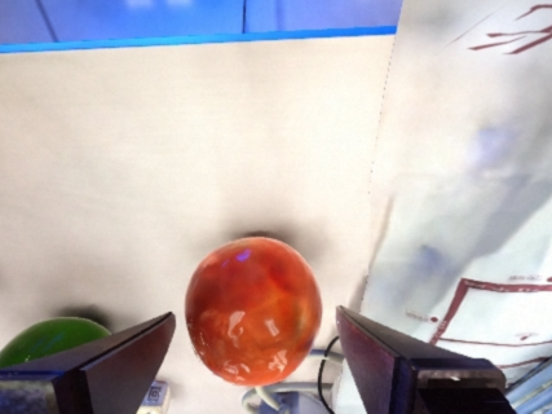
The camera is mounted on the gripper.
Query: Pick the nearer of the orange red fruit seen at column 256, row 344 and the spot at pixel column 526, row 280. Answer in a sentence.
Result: I'd say the orange red fruit seen at column 256, row 344.
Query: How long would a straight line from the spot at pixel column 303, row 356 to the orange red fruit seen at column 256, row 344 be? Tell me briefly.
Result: Best guess: 29mm.
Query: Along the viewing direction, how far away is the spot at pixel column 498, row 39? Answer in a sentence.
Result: It's roughly 107mm from the lens.
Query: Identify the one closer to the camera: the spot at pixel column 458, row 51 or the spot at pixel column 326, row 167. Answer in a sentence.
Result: It looks like the spot at pixel column 458, row 51 is nearer.
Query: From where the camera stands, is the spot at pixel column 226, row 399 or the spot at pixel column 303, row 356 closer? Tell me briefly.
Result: The spot at pixel column 303, row 356.
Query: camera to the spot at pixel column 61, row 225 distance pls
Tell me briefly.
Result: Approximately 187mm.
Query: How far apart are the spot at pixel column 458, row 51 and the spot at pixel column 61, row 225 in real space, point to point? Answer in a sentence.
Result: I'd say 231mm.
